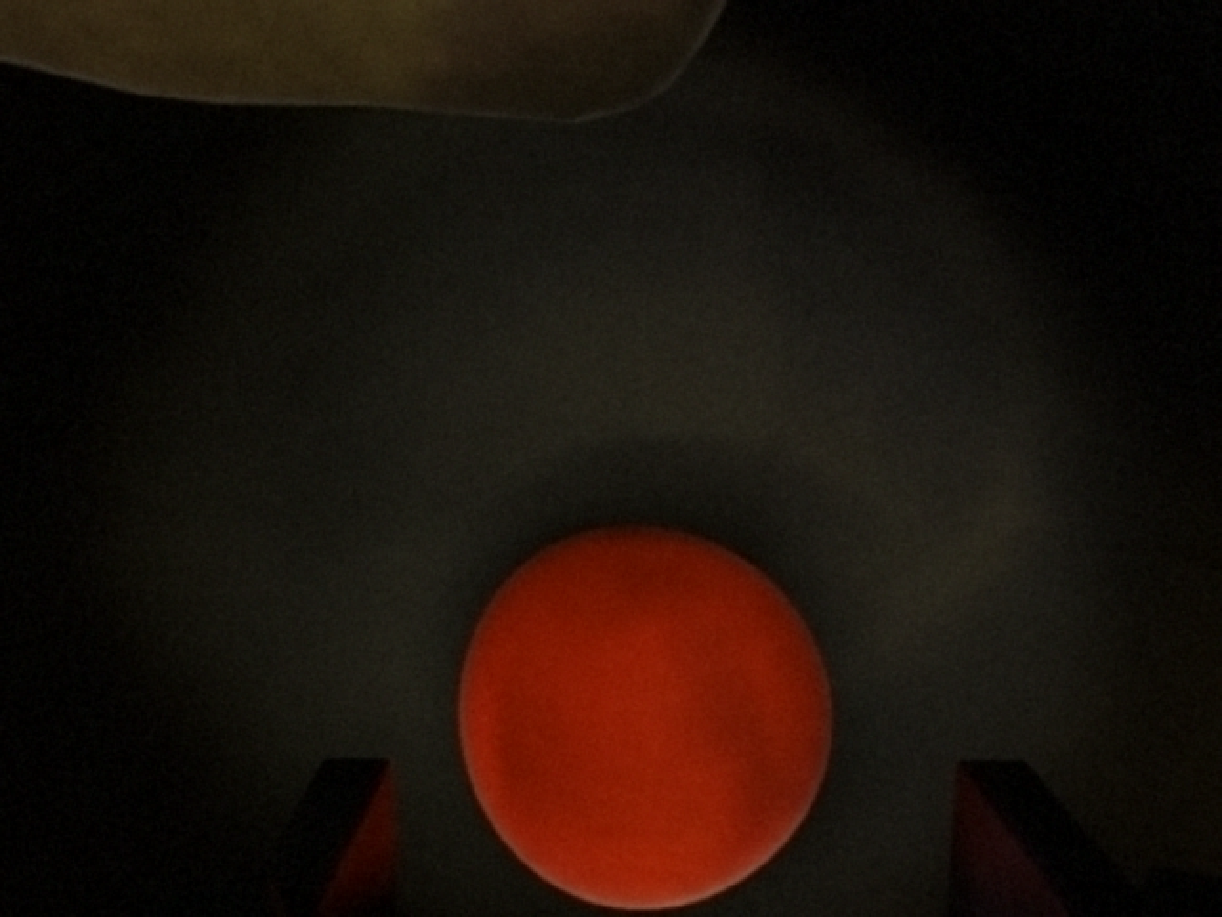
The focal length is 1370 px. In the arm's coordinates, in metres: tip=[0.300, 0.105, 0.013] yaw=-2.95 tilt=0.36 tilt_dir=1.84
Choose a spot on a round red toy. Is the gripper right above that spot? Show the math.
Round red toy: pixel (653, 669)
Spot straight below the gripper: (648, 594)
Gap right in the picture ≈ -0.001 m
Gap up in the picture ≈ 0.011 m (as if seen from straight overhead; perspective puts the point's pixel below the landing spot)
Picture right, in the arm's axes = (cos(yaw), sin(yaw)) = (cos(-2.95), sin(-2.95)) = (-0.982, -0.190)
Picture up, in the arm's axes = (-sin(yaw), cos(yaw)) = (0.190, -0.982)
Move = gap right × picture right + gap up × picture up = -0.001 × (-0.982, -0.190) + 0.011 × (0.190, -0.982) = (0.003, -0.011) m
New position = tip + move = (0.300, 0.105) + (0.003, -0.011) = (0.303, 0.094) m
Length of the move = √(0.003² + (-0.011)²) = 0.011 m
Lined up (within 0.02 m)? 0.011 < 0.02, so yes
